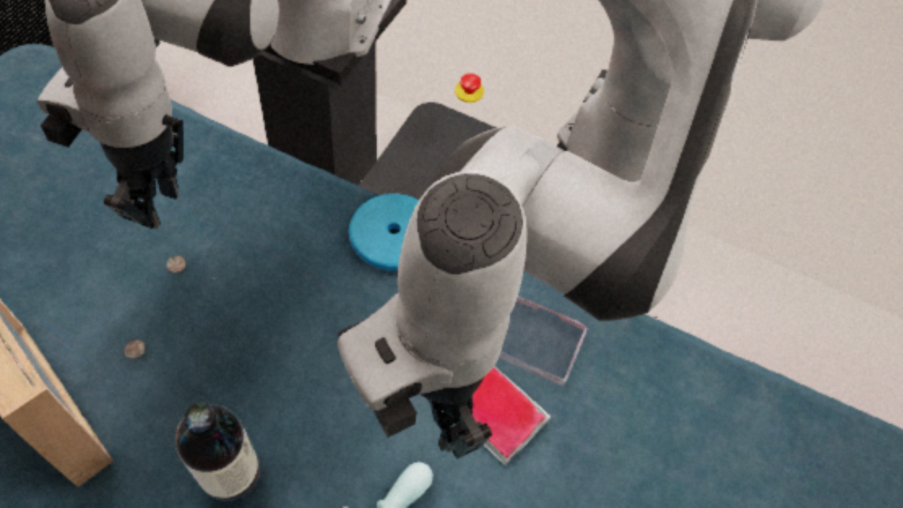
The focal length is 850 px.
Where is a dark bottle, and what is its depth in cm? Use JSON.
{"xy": [234, 476], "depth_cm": 86.0}
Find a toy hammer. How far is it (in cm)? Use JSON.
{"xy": [416, 484], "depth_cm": 91.3}
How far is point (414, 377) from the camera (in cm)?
64.4
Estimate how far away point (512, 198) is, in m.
0.560
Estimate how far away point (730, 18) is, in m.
0.542
